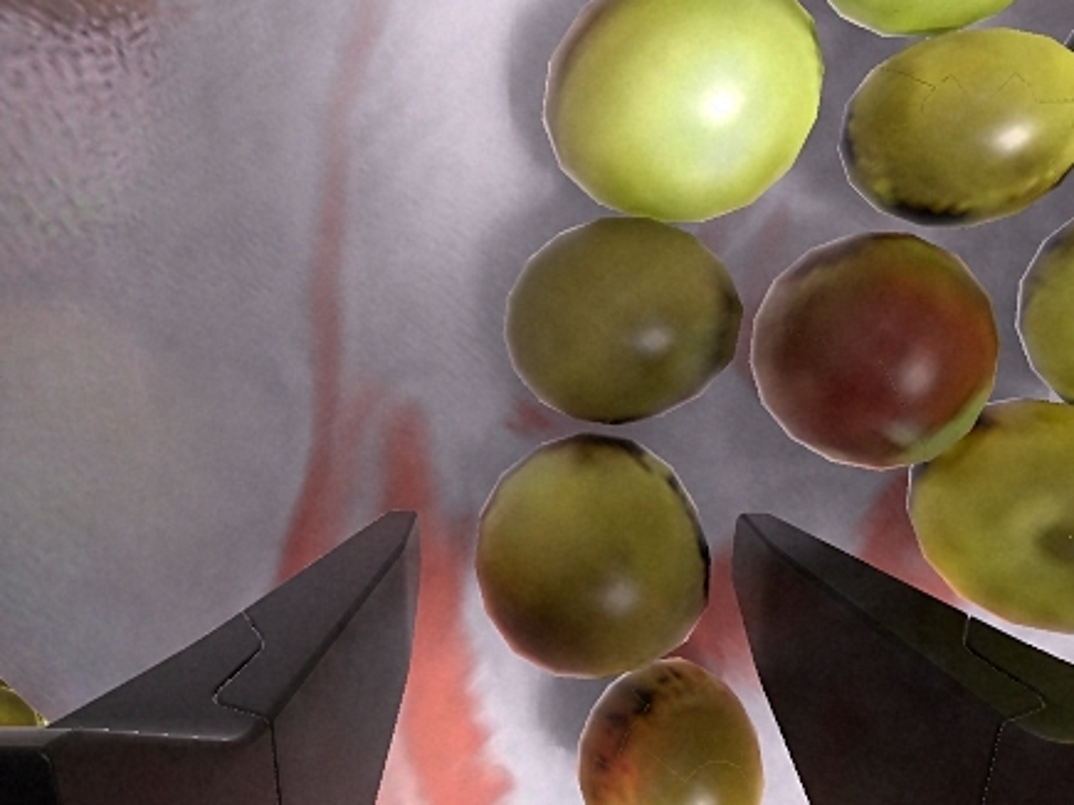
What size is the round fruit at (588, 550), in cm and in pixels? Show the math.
Real size ≈ 3.1 cm
Opposite edges: (557, 439), (624, 674)
Size in the image = √((624 − 557)² + (674 − 439)²) = 244 px
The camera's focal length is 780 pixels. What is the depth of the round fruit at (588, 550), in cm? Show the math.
Depth = focal length × real size / size in the image = 780 × 3.1 / 244 = 9.9 cm
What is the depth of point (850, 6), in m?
0.11
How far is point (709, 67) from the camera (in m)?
0.09
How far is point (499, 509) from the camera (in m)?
0.10
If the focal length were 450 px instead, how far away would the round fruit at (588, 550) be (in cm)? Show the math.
Depth = focal length × real size / size in the image = 450 × 3.1 / 244 = 5.7 cm
